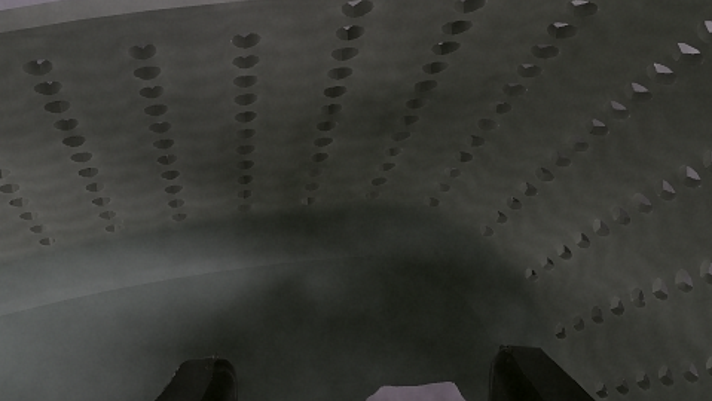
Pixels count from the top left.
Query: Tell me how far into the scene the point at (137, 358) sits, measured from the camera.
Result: It's roughly 0.163 m from the lens.
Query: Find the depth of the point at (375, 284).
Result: 0.169 m.
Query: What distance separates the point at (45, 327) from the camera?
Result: 0.162 m or so.
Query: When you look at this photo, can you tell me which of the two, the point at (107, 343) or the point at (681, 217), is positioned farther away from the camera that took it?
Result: The point at (107, 343) sits farther back.
